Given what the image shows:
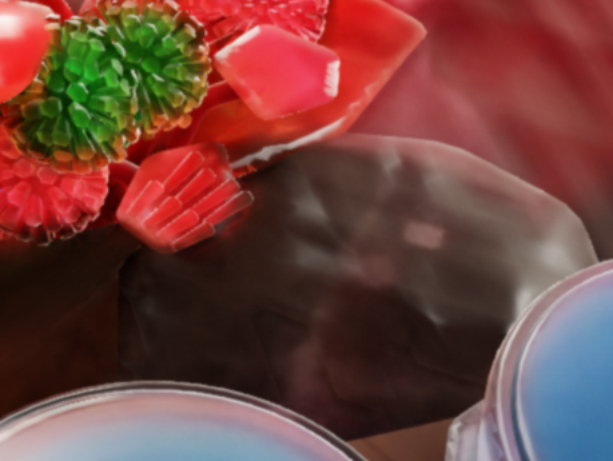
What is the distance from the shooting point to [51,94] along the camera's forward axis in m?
0.801

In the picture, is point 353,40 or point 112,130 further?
point 353,40

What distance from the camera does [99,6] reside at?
881mm

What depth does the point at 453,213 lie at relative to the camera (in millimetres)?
1055

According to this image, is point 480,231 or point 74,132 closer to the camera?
point 74,132

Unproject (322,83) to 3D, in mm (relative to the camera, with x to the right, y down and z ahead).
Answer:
(9, -83, 948)

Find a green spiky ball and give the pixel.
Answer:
[82, 86]

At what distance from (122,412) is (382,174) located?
32.2 cm

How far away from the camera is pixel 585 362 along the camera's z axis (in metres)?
0.785

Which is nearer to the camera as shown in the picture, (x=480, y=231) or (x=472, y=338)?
(x=472, y=338)

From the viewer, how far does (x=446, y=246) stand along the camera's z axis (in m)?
1.027

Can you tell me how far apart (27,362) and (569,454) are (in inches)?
15.26

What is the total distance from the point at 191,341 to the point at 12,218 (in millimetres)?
172

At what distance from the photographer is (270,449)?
0.798m

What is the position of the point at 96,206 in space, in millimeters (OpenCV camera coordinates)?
(-105, -12, 840)

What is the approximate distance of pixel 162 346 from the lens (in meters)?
0.964

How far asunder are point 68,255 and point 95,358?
0.387ft

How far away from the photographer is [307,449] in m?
0.801
